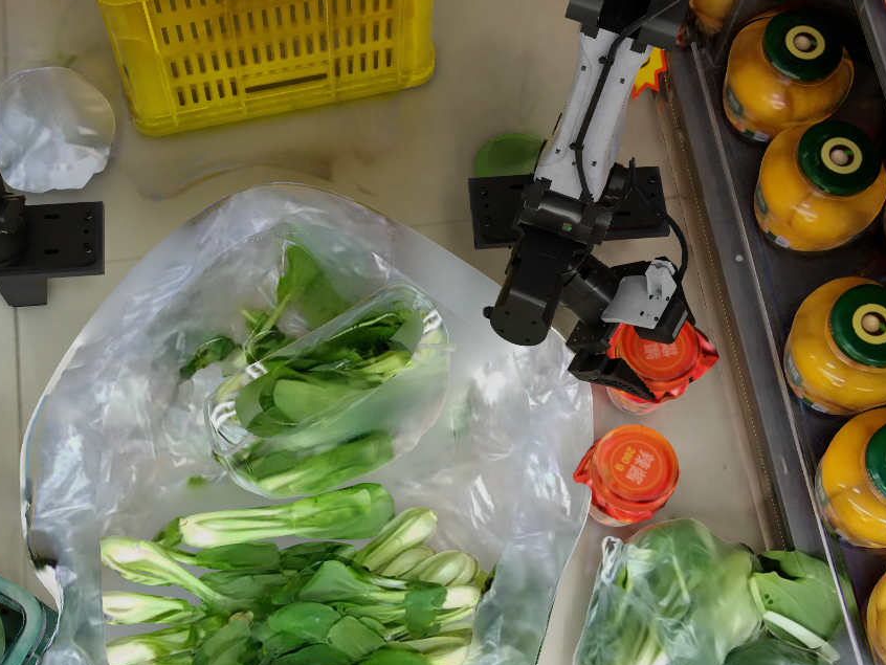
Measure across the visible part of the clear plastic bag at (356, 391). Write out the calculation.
Real size ≈ 24.9 cm
Endpoints: (227, 468), (448, 338)
Size in the image = √((448 - 227)² + (468 - 338)²) = 256 px
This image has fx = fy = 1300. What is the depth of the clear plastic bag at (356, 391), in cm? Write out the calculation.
Distance from the camera = focal length × real size / size in the image = 1300 × 24.9 / 256 = 126.4 cm
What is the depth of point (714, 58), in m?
1.500
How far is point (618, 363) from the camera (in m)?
1.273
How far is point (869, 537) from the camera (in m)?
1.217
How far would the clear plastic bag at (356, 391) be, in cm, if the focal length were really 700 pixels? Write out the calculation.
Distance from the camera = focal length × real size / size in the image = 700 × 24.9 / 256 = 68.1 cm
